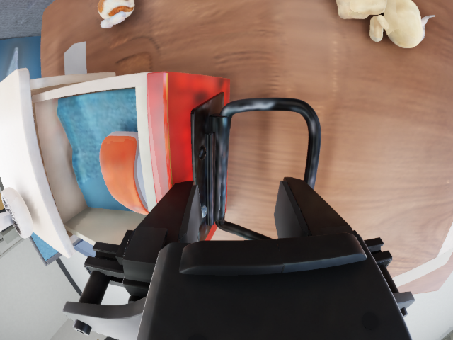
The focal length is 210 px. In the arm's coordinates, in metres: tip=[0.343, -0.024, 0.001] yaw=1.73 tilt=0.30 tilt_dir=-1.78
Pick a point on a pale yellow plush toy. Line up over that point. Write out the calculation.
Pale yellow plush toy: at (395, 19)
Going straight down, the gripper lands at: (259, 150)
Error right in the picture ≈ 0.091 m
Error up in the picture ≈ 0.105 m
Picture right, in the arm's axes = (cos(yaw), sin(yaw)) = (cos(1.73), sin(1.73)) = (-0.159, 0.987)
Picture up, in the arm's axes = (-sin(yaw), cos(yaw)) = (-0.987, -0.159)
Move = error right × picture right + error up × picture up = 0.091 × (-0.159, 0.987) + 0.105 × (-0.987, -0.159) = (-0.118, 0.073) m
New position = tip + move = (0.343, -0.024) + (-0.118, 0.073) = (0.225, 0.049) m
Distance to move = √((-0.118)² + 0.073²) = 0.139 m
Lined up to begin with (within 0.02 m)? 0.139 ≥ 0.02, so no
